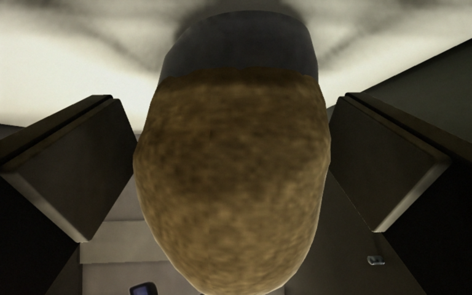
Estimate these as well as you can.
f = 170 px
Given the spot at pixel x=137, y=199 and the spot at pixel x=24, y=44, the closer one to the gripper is the spot at pixel x=24, y=44.
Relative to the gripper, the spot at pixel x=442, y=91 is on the right.
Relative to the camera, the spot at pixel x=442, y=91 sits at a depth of 7.4 cm.
